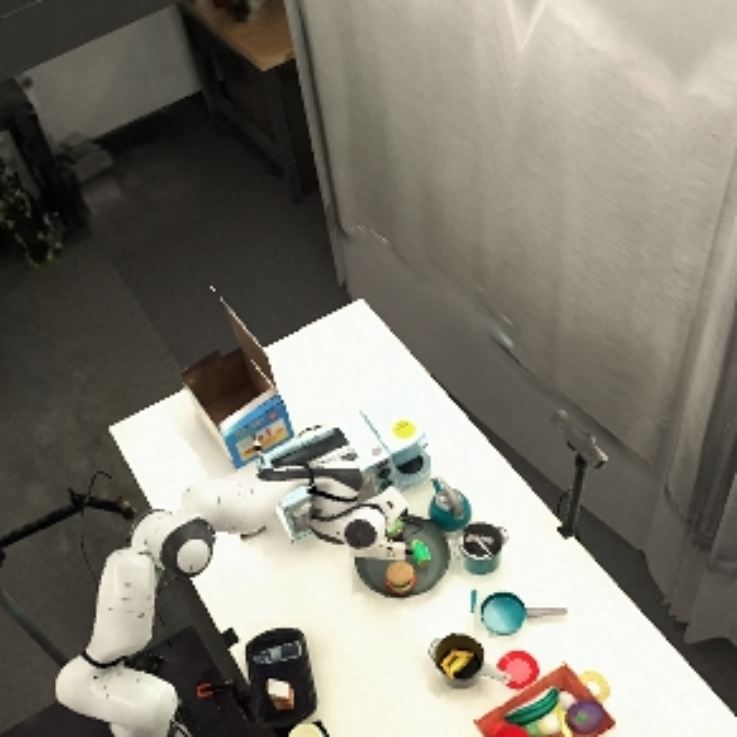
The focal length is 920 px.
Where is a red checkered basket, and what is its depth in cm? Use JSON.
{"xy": [573, 687], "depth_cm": 210.2}
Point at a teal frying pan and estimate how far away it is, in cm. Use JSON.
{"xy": [510, 609], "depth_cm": 229.6}
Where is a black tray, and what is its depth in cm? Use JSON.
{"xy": [307, 702], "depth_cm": 222.5}
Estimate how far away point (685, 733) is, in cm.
206.4
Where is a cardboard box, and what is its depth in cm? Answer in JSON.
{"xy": [224, 378], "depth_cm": 278.8}
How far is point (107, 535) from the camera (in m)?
3.566
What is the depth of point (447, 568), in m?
2.348
